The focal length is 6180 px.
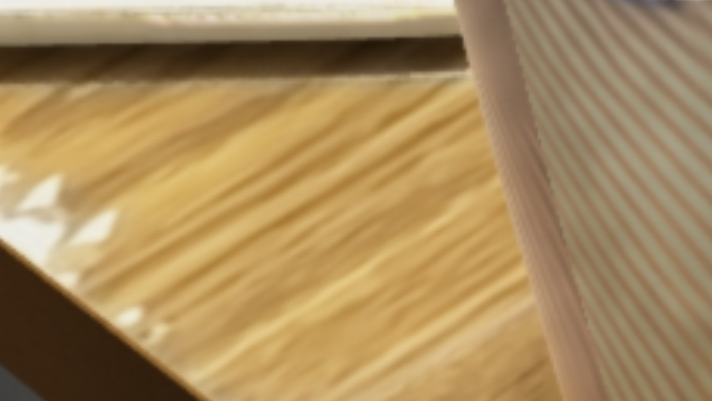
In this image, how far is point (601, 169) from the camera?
69.4 centimetres

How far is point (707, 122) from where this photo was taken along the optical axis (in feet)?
2.23

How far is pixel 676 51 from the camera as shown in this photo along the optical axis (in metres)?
0.68

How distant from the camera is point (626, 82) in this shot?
2.234 feet

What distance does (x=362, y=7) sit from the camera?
81.9cm

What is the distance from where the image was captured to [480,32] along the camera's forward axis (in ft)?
2.29

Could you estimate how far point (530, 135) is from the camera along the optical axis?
701mm

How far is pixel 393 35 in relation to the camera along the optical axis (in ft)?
2.69

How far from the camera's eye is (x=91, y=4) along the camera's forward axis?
831mm
